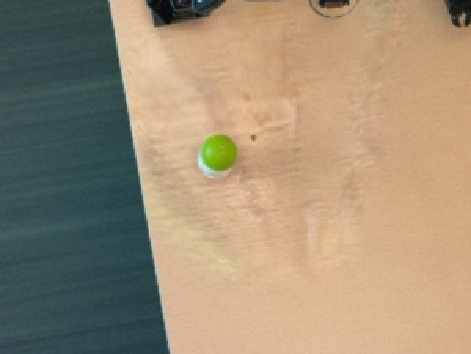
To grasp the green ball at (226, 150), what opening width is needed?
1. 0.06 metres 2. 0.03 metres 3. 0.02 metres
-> 1.
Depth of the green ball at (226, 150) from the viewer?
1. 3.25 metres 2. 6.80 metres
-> 1.
